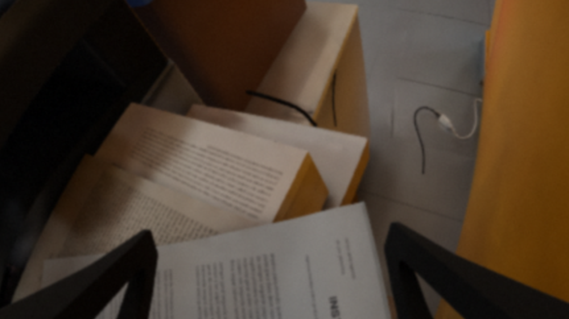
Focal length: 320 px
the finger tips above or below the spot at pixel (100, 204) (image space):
below
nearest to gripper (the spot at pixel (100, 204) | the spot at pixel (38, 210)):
the spot at pixel (100, 204)
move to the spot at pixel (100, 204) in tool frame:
153 mm to the left, 83 mm down and 125 mm forward
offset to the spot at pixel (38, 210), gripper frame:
240 mm to the left, 97 mm down and 127 mm forward
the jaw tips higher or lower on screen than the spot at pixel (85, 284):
higher
